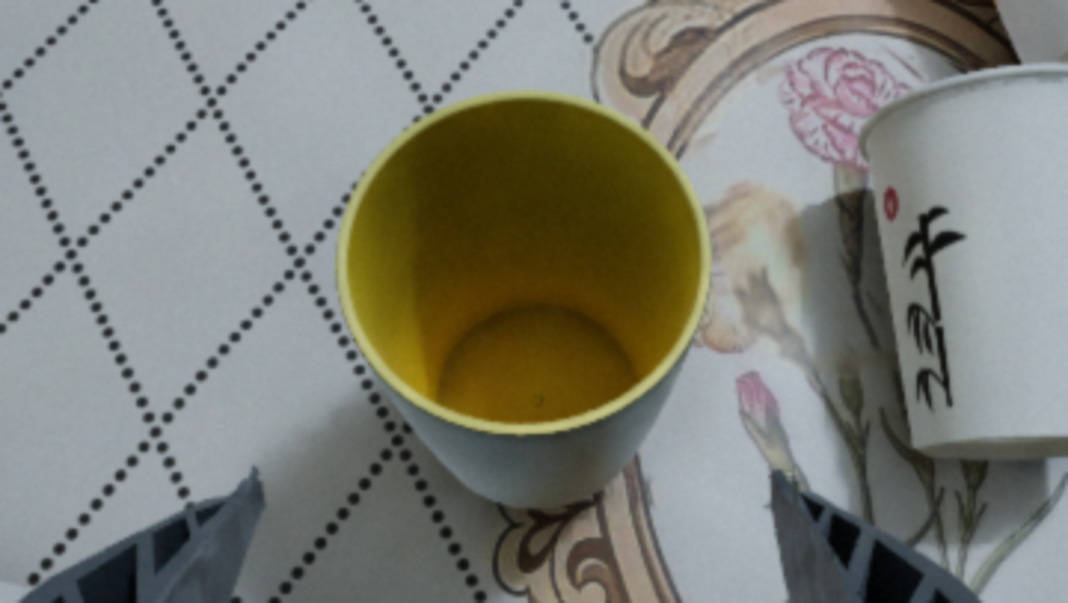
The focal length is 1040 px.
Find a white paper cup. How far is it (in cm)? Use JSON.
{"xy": [1033, 218], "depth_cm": 24.9}
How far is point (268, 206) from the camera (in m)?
0.318
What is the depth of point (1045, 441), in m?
0.286
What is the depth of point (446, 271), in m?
0.263
